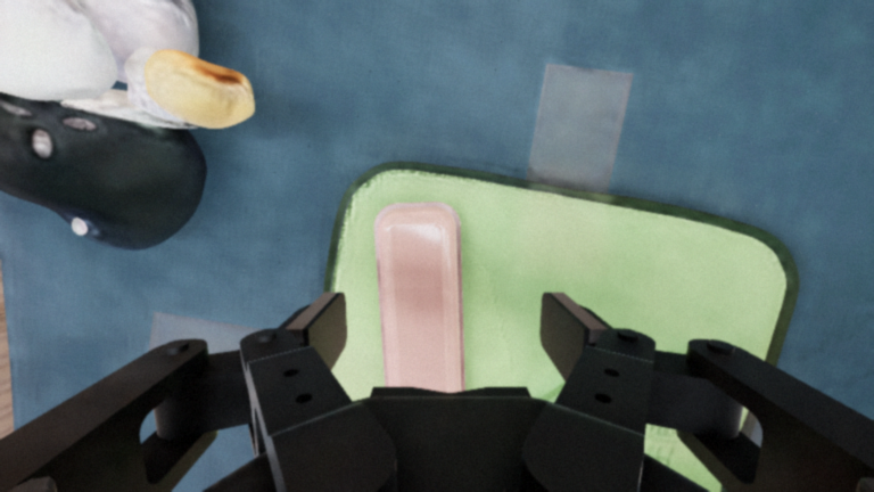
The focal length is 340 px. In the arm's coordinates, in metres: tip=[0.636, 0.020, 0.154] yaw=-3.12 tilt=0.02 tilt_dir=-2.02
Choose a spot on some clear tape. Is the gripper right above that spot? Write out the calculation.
Clear tape: pixel (561, 136)
Where the gripper would land: (440, 277)
Error right in the image: about 0.075 m
Error up in the image: about 0.081 m
Image right, in the arm's axes = (cos(yaw), sin(yaw)) = (cos(-3.12), sin(-3.12)) = (-1.000, -0.022)
Image up, in the arm's axes = (-sin(yaw), cos(yaw)) = (0.022, -1.000)
Move = error right * image right + error up * image up = 0.075 * (-1.000, -0.022) + 0.081 * (0.022, -1.000) = (-0.073, -0.083) m
Target = tip + move = (0.636, 0.020) + (-0.073, -0.083) = (0.563, -0.063) m
Distance to move = sqrt((-0.073)^2 + (-0.083)^2) = 0.111 m
Lined up (within 0.02 m)? 0.111 >= 0.02, so no
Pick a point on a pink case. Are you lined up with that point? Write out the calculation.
Pink case: pixel (422, 322)
Where the gripper would land: (440, 277)
Error right in the image: about -0.010 m
Error up in the image: about -0.027 m
Image right, in the arm's axes = (cos(yaw), sin(yaw)) = (cos(-3.12), sin(-3.12)) = (-1.000, -0.022)
Image up, in the arm's axes = (-sin(yaw), cos(yaw)) = (0.022, -1.000)
Move = error right * image right + error up * image up = -0.010 * (-1.000, -0.022) + (-0.027) * (0.022, -1.000) = (0.009, 0.027) m
Target = tip + move = (0.636, 0.020) + (0.009, 0.027) = (0.645, 0.047) m
Distance to move = sqrt(0.009^2 + 0.027^2) = 0.028 m
Lined up (within 0.02 m)? 0.028 >= 0.02, so no
